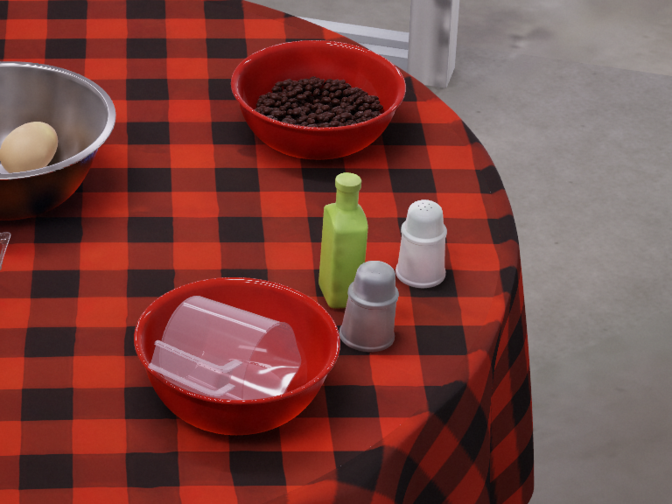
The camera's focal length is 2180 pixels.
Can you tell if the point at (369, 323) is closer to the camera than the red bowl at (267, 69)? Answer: Yes.
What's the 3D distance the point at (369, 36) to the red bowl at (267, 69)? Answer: 5 feet.
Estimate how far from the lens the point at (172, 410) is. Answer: 6 feet.
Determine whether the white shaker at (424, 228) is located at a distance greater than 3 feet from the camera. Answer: Yes.
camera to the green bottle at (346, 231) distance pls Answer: 6 feet.
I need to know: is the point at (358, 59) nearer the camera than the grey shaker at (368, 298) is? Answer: No.
